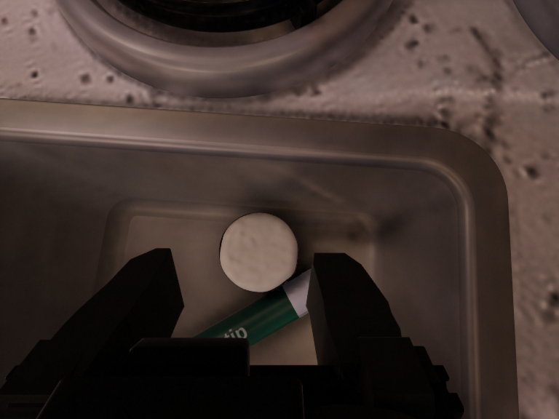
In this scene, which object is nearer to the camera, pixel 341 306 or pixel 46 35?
pixel 341 306

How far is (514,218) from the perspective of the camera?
0.319 feet

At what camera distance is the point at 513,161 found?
10.1 cm

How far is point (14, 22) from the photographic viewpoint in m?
0.111

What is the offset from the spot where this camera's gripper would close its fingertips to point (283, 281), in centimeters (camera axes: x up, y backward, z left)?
(-0.9, -2.7, -1.4)

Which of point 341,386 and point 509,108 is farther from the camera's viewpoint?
point 509,108

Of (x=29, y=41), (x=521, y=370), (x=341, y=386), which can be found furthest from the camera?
(x=29, y=41)

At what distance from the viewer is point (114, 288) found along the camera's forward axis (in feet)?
0.270

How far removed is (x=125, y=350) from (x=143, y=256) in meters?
0.029

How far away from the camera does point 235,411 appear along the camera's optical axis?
32mm

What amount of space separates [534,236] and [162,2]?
0.133 meters

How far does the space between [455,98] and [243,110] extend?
72 millimetres

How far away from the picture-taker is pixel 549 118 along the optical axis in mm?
103

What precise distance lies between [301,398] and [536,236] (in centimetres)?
10.0

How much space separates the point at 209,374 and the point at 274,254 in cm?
9.4

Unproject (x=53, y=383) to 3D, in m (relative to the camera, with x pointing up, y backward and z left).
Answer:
(-0.033, -0.059, 0.043)

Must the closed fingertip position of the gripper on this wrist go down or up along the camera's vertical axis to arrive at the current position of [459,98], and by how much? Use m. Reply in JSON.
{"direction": "up", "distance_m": 0.060}

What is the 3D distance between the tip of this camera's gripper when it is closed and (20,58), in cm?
10.9

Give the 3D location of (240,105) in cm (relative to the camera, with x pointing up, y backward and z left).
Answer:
(3.5, -10.5, 1.3)

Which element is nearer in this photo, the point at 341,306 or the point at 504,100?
the point at 341,306

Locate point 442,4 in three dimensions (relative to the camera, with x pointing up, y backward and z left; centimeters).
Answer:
(7.4, -11.2, -5.9)

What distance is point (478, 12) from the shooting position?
11.1 cm

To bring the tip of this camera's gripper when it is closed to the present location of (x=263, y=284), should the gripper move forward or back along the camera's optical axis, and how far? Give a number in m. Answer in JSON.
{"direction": "forward", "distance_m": 0.026}

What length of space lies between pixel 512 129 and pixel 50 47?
0.161 metres

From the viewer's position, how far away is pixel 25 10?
11.2cm

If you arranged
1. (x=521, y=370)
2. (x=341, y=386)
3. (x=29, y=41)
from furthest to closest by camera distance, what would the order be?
(x=29, y=41) > (x=521, y=370) > (x=341, y=386)

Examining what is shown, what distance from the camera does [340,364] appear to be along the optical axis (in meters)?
0.066
